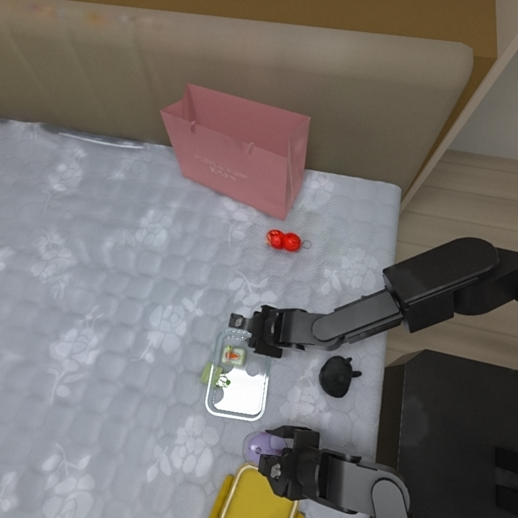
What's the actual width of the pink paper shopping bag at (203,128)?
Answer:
36.8cm
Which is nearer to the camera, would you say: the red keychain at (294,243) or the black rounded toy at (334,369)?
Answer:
the black rounded toy
